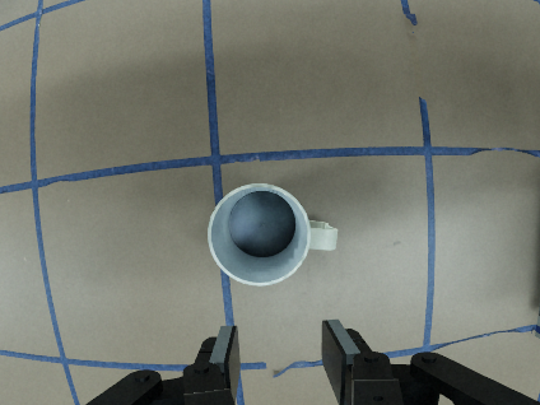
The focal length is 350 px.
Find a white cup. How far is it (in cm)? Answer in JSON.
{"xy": [271, 234], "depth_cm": 36.7}
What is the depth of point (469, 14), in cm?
32.9
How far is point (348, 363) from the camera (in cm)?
11.1
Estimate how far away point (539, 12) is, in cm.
31.7
